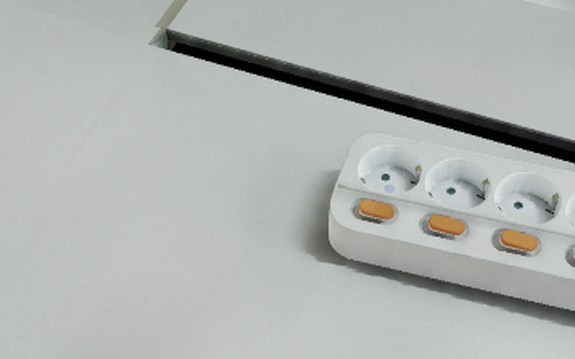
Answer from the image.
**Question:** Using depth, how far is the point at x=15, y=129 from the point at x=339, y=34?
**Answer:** About 24.3cm, straight-line.

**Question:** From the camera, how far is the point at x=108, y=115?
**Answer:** The camera is 62.6cm from the point at x=108, y=115.

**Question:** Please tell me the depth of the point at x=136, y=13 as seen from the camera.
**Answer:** 69.3cm.

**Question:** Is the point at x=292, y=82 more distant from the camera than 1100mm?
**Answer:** no

